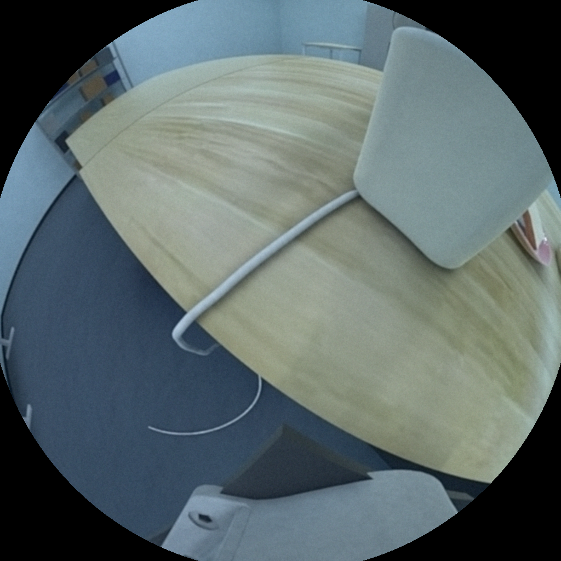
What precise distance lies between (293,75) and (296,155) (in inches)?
18.44

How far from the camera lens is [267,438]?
2.247ft

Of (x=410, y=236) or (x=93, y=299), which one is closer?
(x=410, y=236)

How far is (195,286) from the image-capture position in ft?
0.484

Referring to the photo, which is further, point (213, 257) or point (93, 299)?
point (93, 299)

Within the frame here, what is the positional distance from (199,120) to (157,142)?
8.4 centimetres

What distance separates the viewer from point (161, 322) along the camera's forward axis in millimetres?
889

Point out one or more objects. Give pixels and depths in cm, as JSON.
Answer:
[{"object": "toaster cord", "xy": [323, 210], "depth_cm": 15.8}, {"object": "white toaster", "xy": [451, 155], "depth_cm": 7.0}]

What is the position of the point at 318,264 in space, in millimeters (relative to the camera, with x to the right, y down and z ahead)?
(28, -12, 148)

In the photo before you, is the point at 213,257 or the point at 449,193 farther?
the point at 213,257

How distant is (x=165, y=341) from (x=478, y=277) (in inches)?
43.22

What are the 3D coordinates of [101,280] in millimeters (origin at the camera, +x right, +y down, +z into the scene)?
(-1235, -2, 1005)

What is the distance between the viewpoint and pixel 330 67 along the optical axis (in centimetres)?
42.9

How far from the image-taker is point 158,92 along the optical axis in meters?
0.478

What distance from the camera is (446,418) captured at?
0.096m

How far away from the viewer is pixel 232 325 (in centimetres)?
13.6

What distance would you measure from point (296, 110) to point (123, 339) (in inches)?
49.52

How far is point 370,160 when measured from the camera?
0.128 meters
